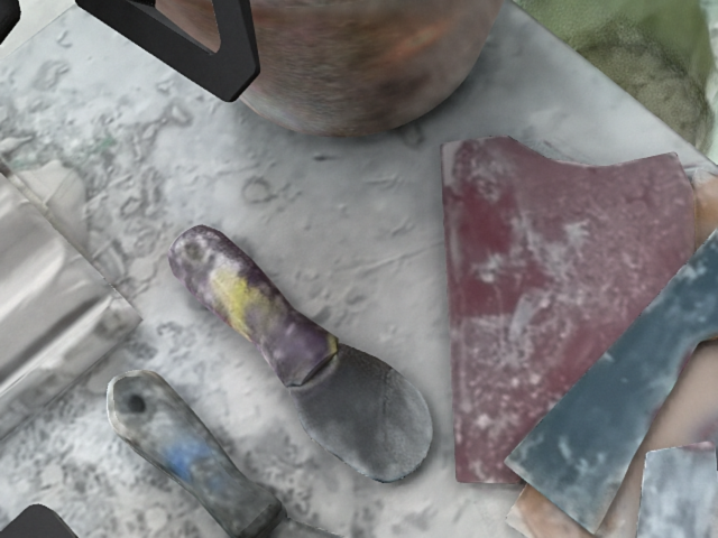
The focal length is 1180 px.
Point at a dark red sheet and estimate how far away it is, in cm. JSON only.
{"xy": [563, 256], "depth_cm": 59.4}
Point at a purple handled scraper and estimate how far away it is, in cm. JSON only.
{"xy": [340, 396], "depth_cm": 57.9}
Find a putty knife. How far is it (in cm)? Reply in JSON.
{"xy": [138, 392], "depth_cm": 56.9}
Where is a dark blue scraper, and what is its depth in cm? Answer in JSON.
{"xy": [582, 443], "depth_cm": 55.6}
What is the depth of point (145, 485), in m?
0.58
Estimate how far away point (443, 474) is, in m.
0.57
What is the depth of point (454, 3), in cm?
50.6
